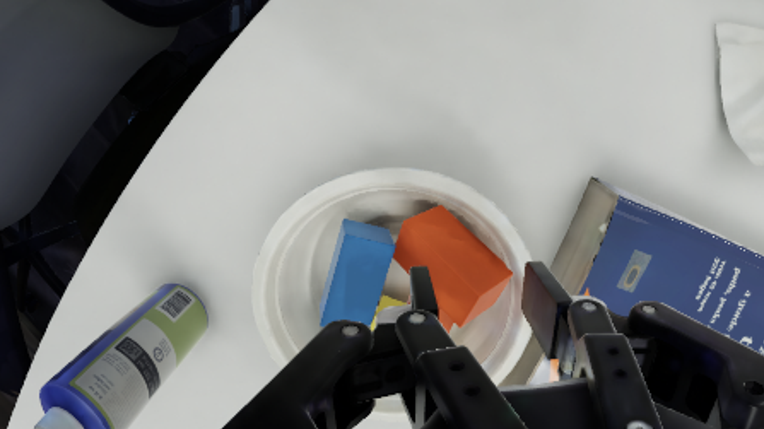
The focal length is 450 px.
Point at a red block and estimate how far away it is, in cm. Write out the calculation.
Pixel: (445, 248)
Opposite edges: (409, 218), (491, 305)
Apparent span = √((491 − 409)² + (305 − 218)²) = 120 px
Physical span ≈ 6.6 cm
Distance from the camera = focal length × physical span ÷ apparent span = 450 × 6.6 ÷ 120 = 24.8 cm
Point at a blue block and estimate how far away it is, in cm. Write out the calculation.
Pixel: (370, 258)
Opposite edges: (328, 270), (383, 285)
Apparent span = √((383 − 328)² + (285 − 270)²) = 57 px
Physical span ≈ 3.3 cm
Distance from the camera = focal length × physical span ÷ apparent span = 450 × 3.3 ÷ 57 = 26.1 cm
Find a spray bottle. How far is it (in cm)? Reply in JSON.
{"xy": [117, 399], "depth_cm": 18.7}
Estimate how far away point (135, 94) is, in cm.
53.4
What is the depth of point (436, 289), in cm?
23.4
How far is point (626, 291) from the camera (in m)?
0.235
